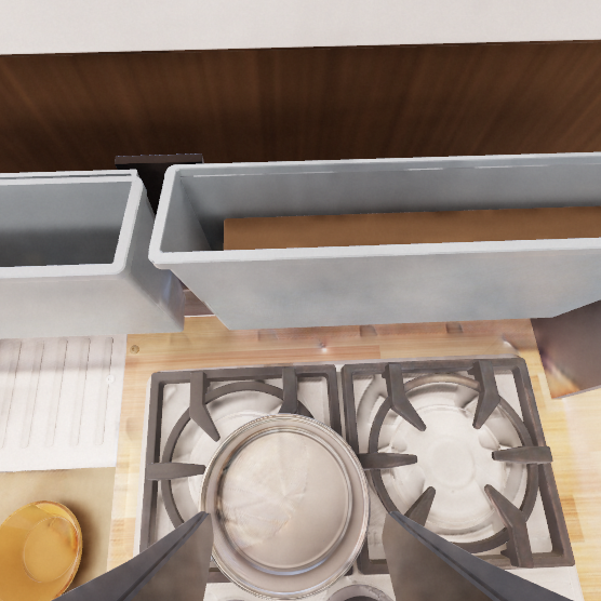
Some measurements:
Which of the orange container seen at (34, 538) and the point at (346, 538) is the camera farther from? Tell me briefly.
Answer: The orange container seen at (34, 538), by depth.
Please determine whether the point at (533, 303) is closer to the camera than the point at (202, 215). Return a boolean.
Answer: False
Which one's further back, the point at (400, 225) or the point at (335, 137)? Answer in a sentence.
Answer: The point at (335, 137) lies farther out.
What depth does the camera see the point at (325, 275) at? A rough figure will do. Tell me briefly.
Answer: Estimated at 7 in.
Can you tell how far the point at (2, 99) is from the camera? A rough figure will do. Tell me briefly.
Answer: Close to 11 in.
